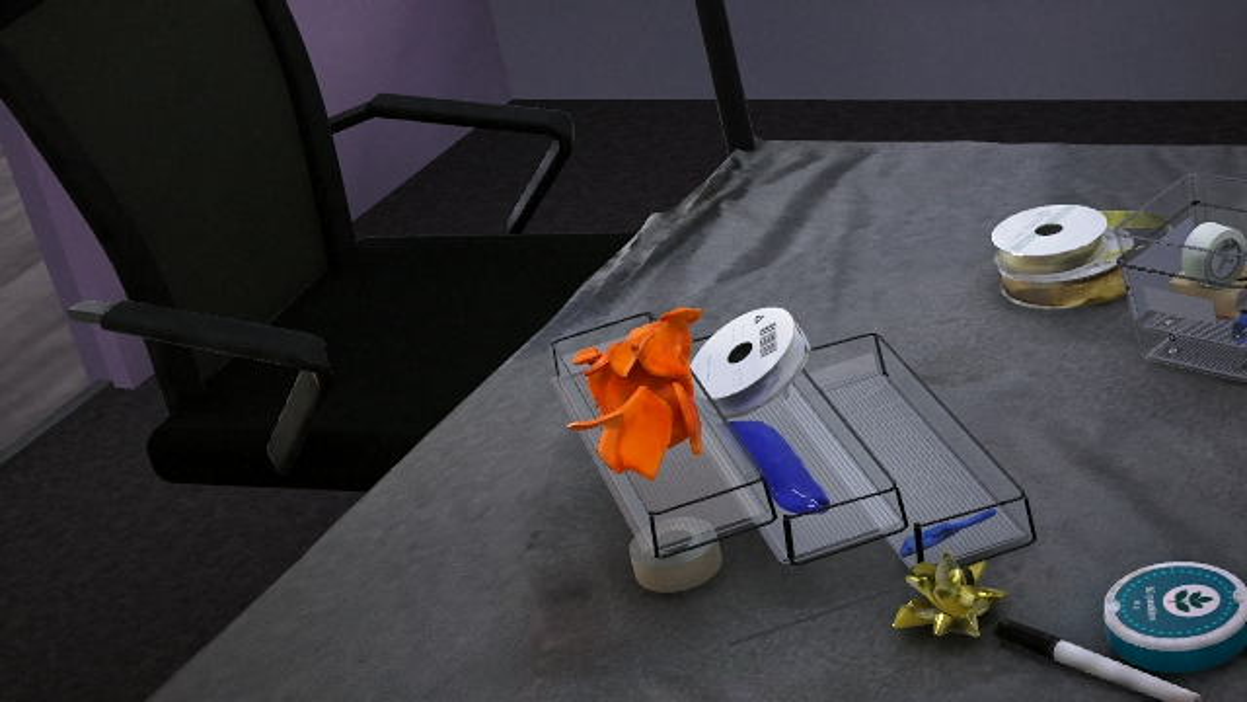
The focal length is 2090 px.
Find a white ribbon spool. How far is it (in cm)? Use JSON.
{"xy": [1053, 254], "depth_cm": 148.1}
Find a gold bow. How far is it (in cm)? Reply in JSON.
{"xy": [969, 601], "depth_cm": 116.3}
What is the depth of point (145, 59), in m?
2.286
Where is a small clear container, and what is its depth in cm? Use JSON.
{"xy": [1179, 307], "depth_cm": 134.8}
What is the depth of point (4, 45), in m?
2.127
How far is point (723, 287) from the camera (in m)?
1.641
